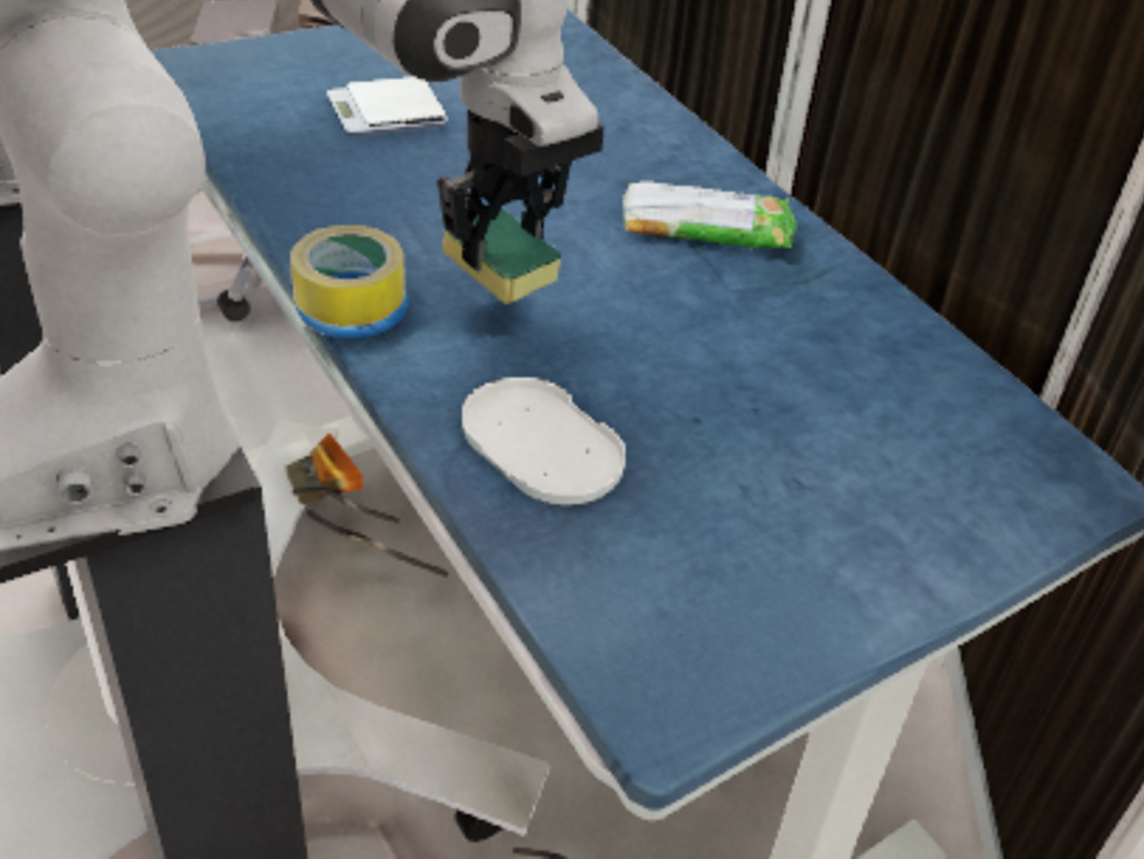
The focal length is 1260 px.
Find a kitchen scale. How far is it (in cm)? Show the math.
Location: (381, 108)
Opposite edges: (335, 111), (436, 100)
Size in the image = √((436 - 335)² + (111 - 100)²) = 102 px
True size ≈ 12.0 cm
Depth = focal length × true size / size in the image = 1260 × 12.0 / 102 = 148.2 cm
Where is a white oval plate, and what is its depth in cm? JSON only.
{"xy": [533, 454], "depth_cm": 112.5}
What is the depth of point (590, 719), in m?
0.929
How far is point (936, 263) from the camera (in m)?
1.620
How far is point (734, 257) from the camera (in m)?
1.417
